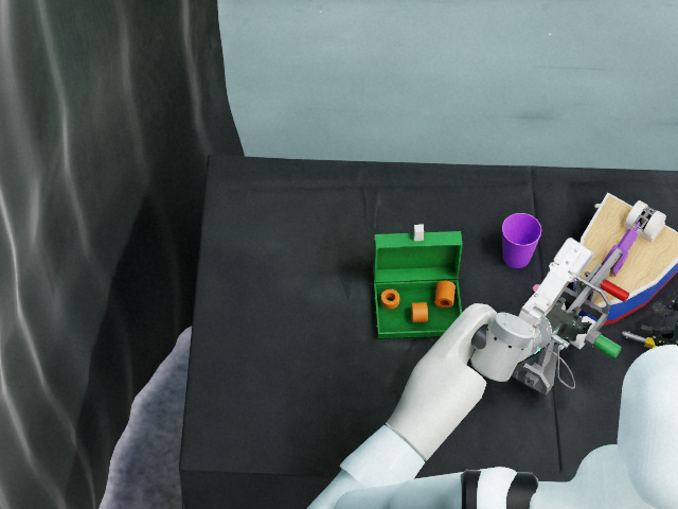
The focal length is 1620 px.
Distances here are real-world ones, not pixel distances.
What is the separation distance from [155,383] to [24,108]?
1138mm

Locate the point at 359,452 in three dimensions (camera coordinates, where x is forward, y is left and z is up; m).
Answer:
(2.151, -0.027, -0.262)

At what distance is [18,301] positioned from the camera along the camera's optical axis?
8.176 feet

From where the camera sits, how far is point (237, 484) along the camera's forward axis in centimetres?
247.5

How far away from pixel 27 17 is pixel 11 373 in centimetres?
56.6

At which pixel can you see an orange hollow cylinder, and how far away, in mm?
(443, 298), 2580 mm

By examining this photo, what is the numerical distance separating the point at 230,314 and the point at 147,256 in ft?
1.660

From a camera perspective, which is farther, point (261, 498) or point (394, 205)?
point (394, 205)

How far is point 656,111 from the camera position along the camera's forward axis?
10.006 ft

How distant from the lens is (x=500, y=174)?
9.056 ft

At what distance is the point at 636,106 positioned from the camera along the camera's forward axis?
304.0cm

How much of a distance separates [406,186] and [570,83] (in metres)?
0.448

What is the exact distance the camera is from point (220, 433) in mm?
2479

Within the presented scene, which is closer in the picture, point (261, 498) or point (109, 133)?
point (261, 498)

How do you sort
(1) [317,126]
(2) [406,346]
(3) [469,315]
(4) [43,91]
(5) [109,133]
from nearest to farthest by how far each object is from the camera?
(3) [469,315]
(4) [43,91]
(2) [406,346]
(5) [109,133]
(1) [317,126]

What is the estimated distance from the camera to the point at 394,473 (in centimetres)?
213.2

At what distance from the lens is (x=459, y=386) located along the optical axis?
2156 millimetres

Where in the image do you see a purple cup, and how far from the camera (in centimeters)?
[514, 242], 266.7 centimeters

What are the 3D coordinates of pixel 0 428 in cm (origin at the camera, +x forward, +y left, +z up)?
(240.9, 50.2, -25.9)
